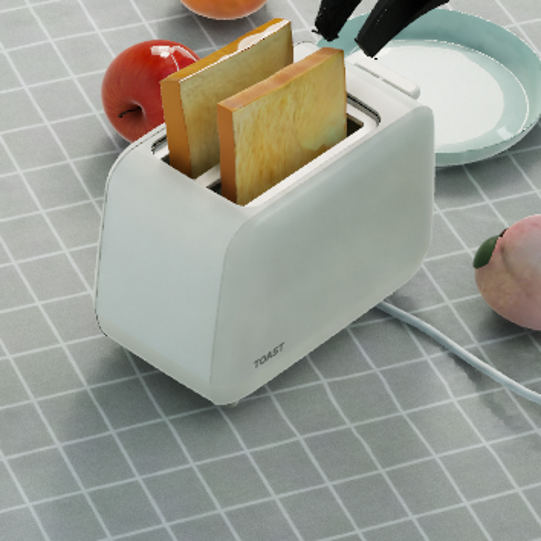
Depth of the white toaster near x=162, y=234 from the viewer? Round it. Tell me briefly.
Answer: 2.4 m from the camera.
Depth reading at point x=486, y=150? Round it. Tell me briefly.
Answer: Roughly 2.7 m from the viewpoint.
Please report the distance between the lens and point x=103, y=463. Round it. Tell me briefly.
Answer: It's 2.4 m away.
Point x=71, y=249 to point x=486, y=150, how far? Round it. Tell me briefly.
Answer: Looks like 0.3 m.
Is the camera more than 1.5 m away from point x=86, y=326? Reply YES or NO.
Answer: YES
